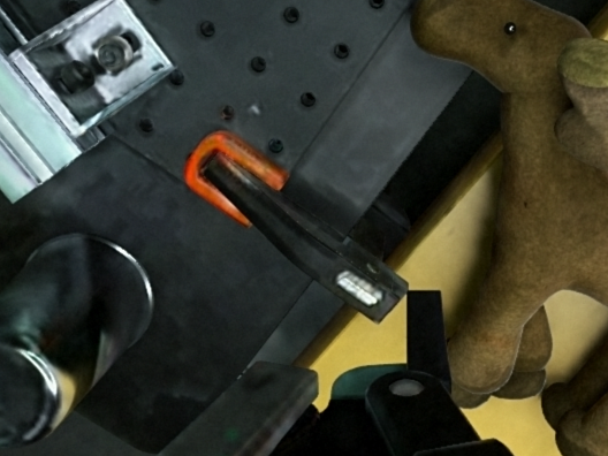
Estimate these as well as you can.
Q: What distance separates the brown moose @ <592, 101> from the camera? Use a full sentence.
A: By my estimate, the brown moose @ <592, 101> is 29.7 cm from the camera.
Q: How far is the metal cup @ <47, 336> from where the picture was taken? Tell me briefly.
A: The metal cup @ <47, 336> is at a depth of 33.9 cm.
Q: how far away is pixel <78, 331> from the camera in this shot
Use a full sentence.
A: Relative to the camera, pixel <78, 331> sits at a depth of 35.4 cm.
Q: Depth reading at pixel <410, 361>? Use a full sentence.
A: The estimated depth of pixel <410, 361> from the camera is 13.5 cm.
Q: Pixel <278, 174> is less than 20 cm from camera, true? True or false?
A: False
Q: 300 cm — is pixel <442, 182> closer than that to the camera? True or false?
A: True
